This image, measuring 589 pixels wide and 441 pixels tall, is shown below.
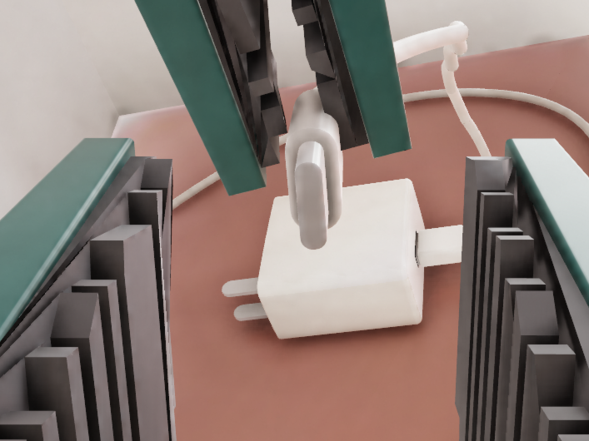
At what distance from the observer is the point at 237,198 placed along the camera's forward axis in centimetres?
41.8

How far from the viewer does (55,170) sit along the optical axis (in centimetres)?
7.3

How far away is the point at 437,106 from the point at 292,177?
0.341 meters

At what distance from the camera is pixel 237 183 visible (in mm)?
104

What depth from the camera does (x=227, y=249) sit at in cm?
39.6

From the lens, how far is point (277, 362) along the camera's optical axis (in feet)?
1.131

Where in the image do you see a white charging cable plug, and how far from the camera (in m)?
(449, 240), 0.340 m

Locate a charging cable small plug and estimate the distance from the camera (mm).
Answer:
[320, 175], 87 mm

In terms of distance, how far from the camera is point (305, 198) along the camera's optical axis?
3.44 inches

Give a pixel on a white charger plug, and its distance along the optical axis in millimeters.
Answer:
(383, 232), 335 millimeters

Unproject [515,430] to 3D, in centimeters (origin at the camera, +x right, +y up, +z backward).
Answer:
(1.2, -1.1, -5.4)

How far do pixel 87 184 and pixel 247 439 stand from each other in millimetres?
264

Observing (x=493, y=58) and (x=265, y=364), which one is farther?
(x=493, y=58)

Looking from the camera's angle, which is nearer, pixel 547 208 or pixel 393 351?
pixel 547 208

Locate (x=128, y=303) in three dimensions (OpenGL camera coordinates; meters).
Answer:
(-0.010, -0.005, -0.061)

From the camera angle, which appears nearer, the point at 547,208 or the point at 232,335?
the point at 547,208

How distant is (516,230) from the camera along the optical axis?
6.4 cm

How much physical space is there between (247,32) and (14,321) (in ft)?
0.165

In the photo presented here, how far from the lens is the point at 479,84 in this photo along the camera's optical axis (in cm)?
42.9

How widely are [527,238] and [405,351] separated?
10.90 inches
